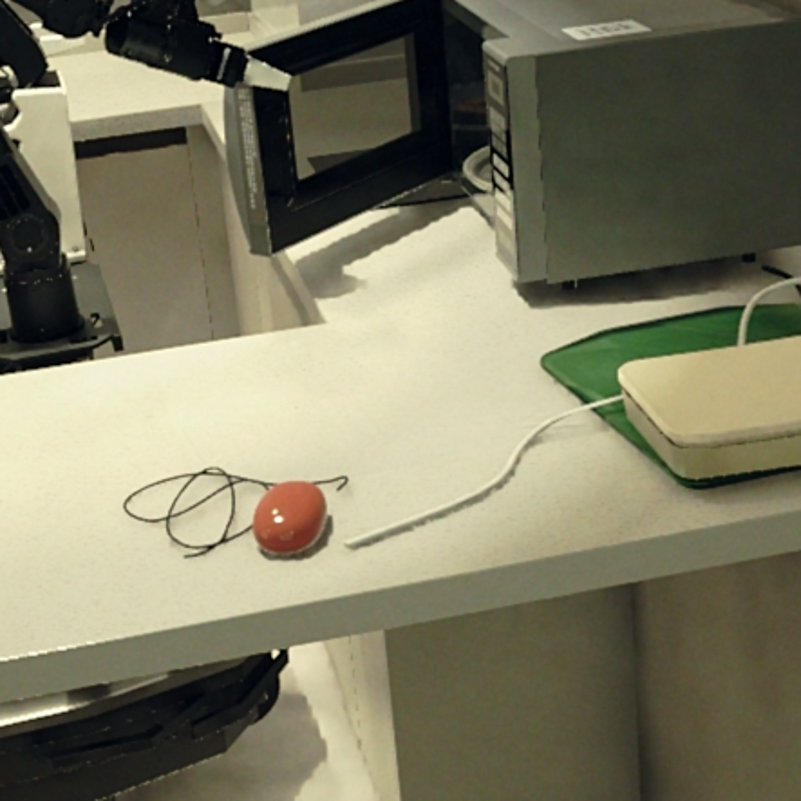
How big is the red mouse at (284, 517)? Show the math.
True size ≈ 6.3 cm
Opposite edges: (253, 517), (327, 517)
Size in the image = 327 − 253 = 74 px
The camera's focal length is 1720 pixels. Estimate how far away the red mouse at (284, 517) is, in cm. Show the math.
Depth = focal length × true size ÷ size in the image = 1720 × 6.3 ÷ 74 = 146.4 cm
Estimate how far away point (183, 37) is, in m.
1.931
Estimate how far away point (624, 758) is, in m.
2.162
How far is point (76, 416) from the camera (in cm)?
176.5
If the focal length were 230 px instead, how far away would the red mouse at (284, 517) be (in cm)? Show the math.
Depth = focal length × true size ÷ size in the image = 230 × 6.3 ÷ 74 = 19.6 cm
